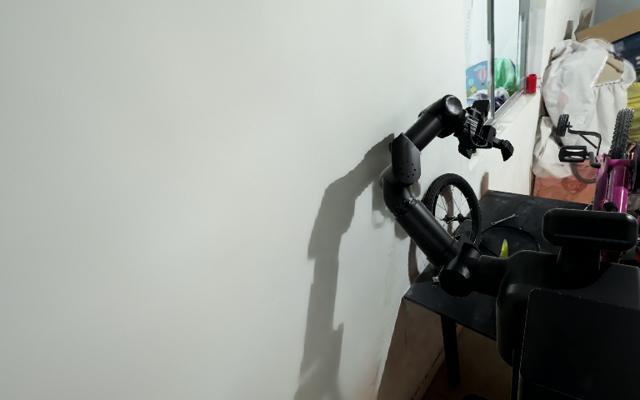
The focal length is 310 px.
the depth at the surface at <547, 202>? Measure in centimeters.
152.2 cm
Can you tell if the surface at <457, 127> is more than 60 cm away from the camera?
yes
How much extra distance from the camera does the pink bike seen at <611, 180> have compared with the surface at <580, 242>? Measure in centimeters.
37.5 cm
Depth reading at the surface at <622, 316>? Measure in centimeters.
46.6 cm
How far off is the surface at <627, 364> from whoever took this picture? Measure in centimeters.
41.2 cm
Guess how far the surface at <540, 298> is from the lens. Measure in centimeters.
52.5 cm
